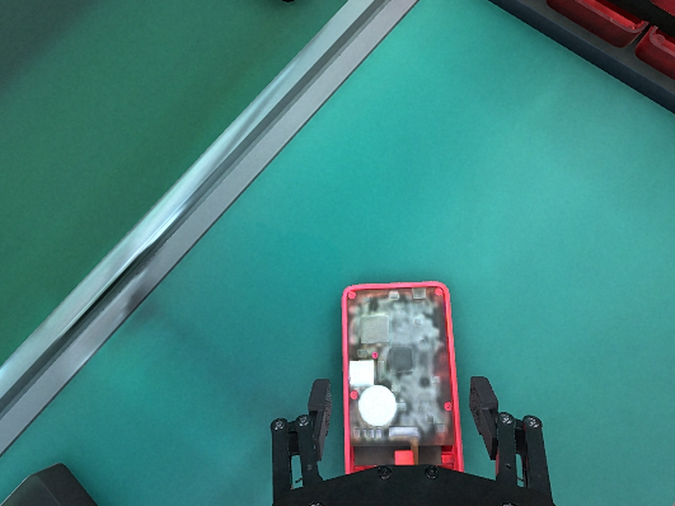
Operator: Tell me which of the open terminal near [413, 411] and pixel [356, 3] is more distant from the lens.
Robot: pixel [356, 3]
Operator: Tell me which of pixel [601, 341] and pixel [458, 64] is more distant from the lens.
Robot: pixel [458, 64]
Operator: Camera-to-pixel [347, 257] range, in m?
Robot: approximately 0.221 m
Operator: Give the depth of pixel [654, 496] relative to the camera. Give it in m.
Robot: approximately 0.175 m
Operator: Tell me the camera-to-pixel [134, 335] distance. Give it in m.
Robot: approximately 0.231 m
